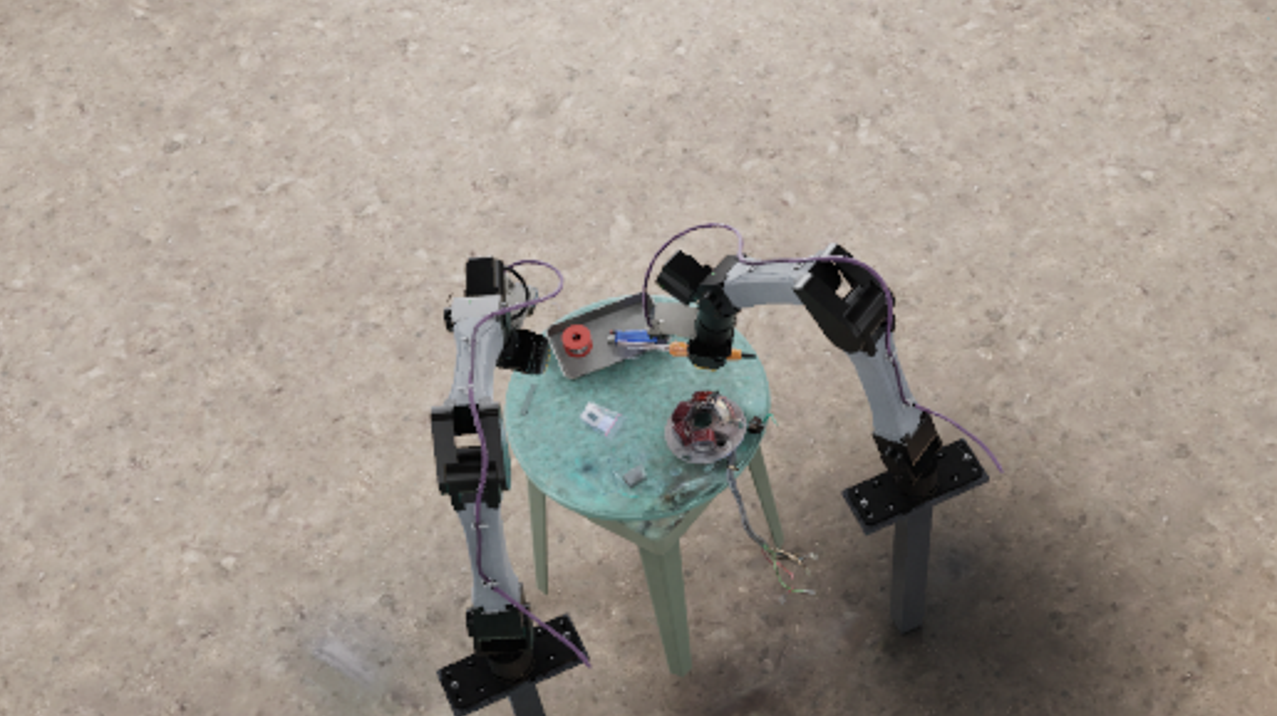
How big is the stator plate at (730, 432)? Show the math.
Actual span: about 11.9 cm
Edges: (676, 455), (731, 401)
Apparent span = sqrt((731 - 676)^2 + (455 - 401)^2) = 77 px
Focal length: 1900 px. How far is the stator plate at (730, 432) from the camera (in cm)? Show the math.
Distance = focal length * actual span / apparent span = 1900 * 11.9 / 77 = 293.6 cm
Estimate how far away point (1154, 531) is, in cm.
335.4
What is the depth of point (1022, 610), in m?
3.286
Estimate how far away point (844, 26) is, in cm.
404.7
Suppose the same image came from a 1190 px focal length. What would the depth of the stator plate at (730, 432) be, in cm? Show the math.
Distance = focal length * actual span / apparent span = 1190 * 11.9 / 77 = 183.9 cm
